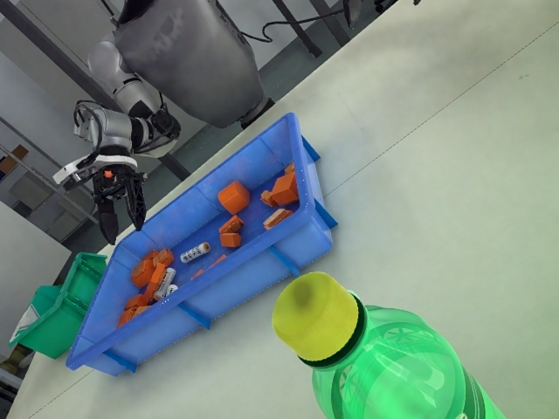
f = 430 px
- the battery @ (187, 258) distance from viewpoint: 61.7 cm
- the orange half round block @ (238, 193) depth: 61.6 cm
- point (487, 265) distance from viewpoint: 31.8 cm
